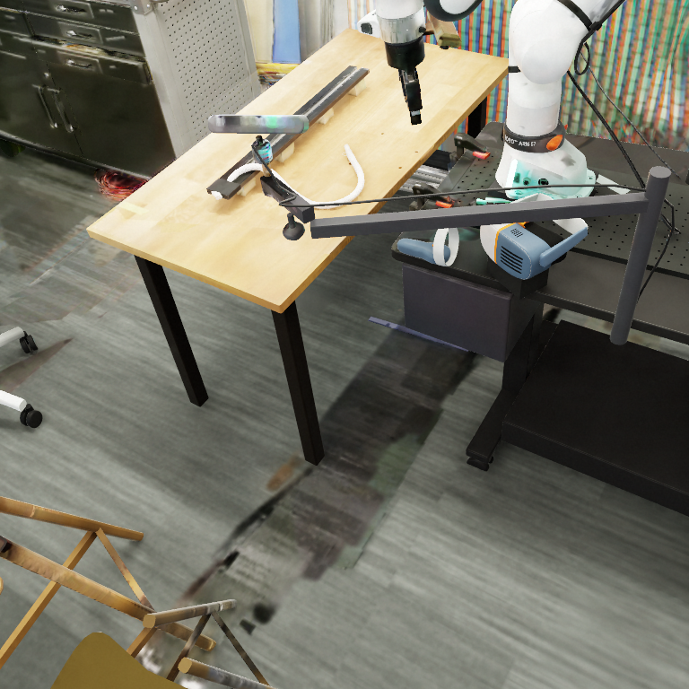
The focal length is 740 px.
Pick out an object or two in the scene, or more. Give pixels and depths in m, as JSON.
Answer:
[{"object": "box", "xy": [442, 313], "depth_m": 1.727}, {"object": "stool", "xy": [22, 557], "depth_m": 1.301}, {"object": "hand controller", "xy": [421, 248], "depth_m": 1.634}, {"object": "black grooved bar", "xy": [317, 110], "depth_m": 2.027}, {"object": "headset", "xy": [529, 258], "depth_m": 1.439}, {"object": "chair", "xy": [26, 414], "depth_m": 2.349}]

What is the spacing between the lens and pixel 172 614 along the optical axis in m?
1.487

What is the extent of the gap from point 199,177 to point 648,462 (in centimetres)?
137.4

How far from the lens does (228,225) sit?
5.914 feet

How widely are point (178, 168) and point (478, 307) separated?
0.911m

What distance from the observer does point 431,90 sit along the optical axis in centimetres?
216.0

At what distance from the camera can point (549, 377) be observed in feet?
6.931

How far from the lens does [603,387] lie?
6.794 feet

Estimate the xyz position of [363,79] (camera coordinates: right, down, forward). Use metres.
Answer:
(0.057, -0.777, 2.180)

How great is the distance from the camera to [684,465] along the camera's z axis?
187.8cm

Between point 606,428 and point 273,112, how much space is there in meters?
1.285

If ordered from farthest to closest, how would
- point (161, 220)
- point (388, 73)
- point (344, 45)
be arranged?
point (344, 45) → point (388, 73) → point (161, 220)

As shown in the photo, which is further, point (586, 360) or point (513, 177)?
point (586, 360)

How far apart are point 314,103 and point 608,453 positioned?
1.225 metres

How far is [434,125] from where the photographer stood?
202.9 cm

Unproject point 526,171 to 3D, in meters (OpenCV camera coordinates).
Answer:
(0.405, -0.385, 1.659)

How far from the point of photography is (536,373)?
2126 millimetres

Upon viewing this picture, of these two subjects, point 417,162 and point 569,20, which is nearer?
point 569,20
